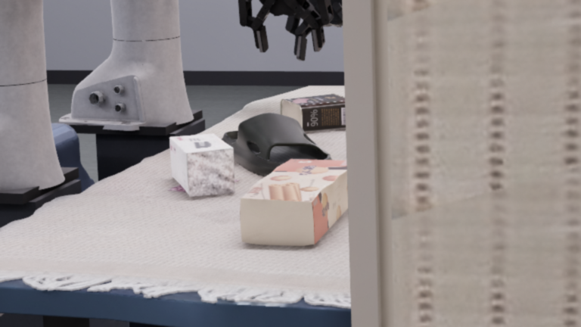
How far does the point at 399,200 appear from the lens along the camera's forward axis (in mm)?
1300

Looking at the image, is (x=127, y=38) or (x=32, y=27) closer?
(x=32, y=27)

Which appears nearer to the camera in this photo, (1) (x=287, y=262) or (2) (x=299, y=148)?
(1) (x=287, y=262)

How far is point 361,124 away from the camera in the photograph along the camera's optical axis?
4.237 feet

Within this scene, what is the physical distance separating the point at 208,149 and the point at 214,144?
3.2 centimetres

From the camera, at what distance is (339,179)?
1749 millimetres

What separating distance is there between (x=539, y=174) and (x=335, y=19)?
1186 millimetres

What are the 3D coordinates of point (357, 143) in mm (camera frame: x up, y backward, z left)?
(18, -1296, -59)

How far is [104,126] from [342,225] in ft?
2.540

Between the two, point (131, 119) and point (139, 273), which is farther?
point (131, 119)

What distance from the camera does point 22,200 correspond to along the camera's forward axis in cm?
190.2

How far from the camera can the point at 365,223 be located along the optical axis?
1308mm

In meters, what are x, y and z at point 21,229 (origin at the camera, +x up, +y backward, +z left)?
(-0.079, -1.758, 0.321)

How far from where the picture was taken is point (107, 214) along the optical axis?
1818mm

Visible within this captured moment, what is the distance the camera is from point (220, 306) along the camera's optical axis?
4.742 feet

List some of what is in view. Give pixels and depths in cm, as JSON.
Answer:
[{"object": "white box", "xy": [194, 167], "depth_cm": 189.1}]

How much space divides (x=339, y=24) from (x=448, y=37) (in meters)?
1.159

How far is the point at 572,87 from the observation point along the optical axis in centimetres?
122.7
